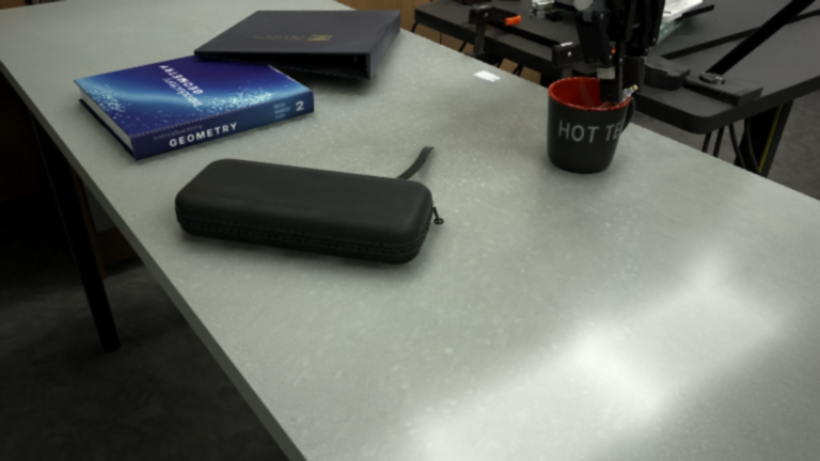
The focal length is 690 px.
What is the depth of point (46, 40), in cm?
113.4
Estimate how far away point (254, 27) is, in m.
1.092
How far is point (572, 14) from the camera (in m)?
1.192
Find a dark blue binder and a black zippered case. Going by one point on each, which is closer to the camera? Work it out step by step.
Dark blue binder: at (321, 34), depth ≈ 103.3 cm
Black zippered case: at (320, 226), depth ≈ 60.7 cm
Comparison: 60.7 < 103.3
Answer: black zippered case
